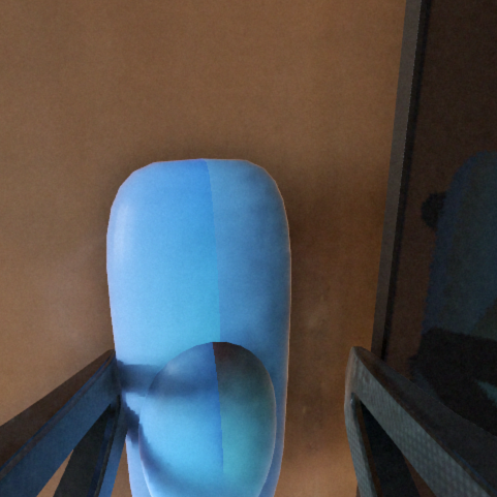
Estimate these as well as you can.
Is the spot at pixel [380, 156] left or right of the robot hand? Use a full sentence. For alignment with the spot at pixel [380, 156], the direction of travel is right.
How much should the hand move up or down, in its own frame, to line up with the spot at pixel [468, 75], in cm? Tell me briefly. Move 7.3 cm up.
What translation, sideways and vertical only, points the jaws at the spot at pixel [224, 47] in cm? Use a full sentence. To line the gripper up with the spot at pixel [224, 47], it should move 0.1 cm left and 8.0 cm up.
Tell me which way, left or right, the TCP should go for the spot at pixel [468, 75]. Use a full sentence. To reach the spot at pixel [468, 75], the hand has to go right.
